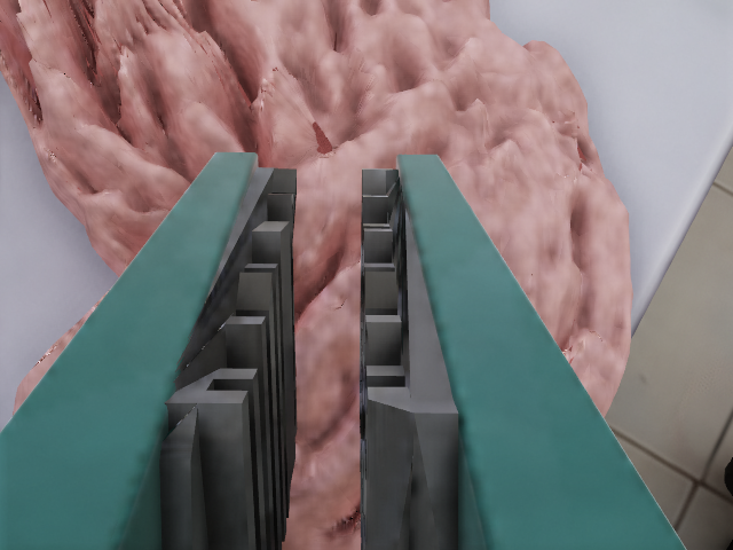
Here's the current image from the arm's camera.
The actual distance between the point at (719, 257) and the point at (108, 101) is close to 87.4 centimetres.
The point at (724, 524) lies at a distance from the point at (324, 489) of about 82.6 centimetres.
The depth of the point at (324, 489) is 9.6 centimetres.
